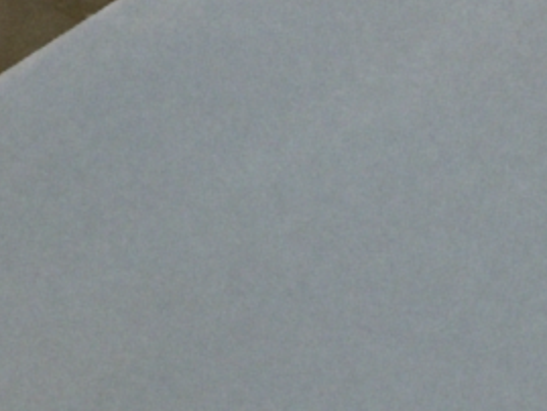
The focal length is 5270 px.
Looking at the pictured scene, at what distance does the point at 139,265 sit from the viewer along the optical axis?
54.2 centimetres

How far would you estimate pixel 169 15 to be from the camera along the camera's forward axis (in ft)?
1.88

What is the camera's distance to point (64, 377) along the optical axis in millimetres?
528

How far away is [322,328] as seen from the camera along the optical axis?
0.53m

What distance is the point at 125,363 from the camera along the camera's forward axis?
530 mm

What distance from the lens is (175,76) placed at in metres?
0.56

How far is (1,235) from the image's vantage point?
1.790 ft

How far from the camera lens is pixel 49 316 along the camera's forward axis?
1.757 ft
